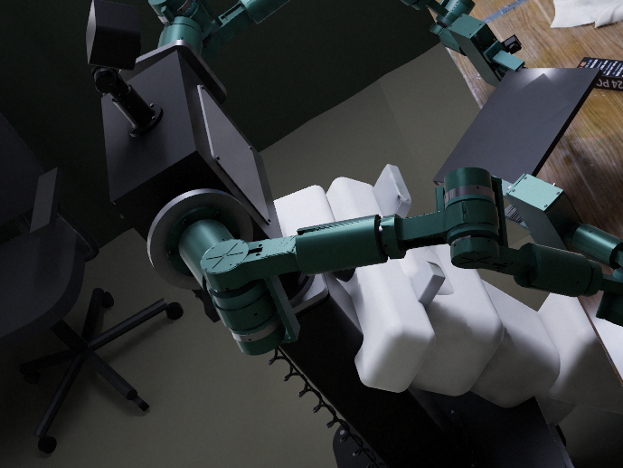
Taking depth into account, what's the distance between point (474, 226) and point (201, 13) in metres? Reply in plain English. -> In the real scene, point (474, 226) and point (201, 13) are separated by 1.01 m, point to point.
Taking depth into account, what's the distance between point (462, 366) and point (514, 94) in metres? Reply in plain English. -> In the real scene, point (462, 366) and point (514, 94) are separated by 0.58 m, point to point.
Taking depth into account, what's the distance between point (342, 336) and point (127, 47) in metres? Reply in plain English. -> In the real scene, point (342, 336) and point (127, 47) are separated by 0.72 m, point to point.
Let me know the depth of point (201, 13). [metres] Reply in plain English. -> Relative to the camera, point (201, 13) sits at a depth of 2.41 m.
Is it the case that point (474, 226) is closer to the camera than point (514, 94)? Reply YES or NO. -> YES.
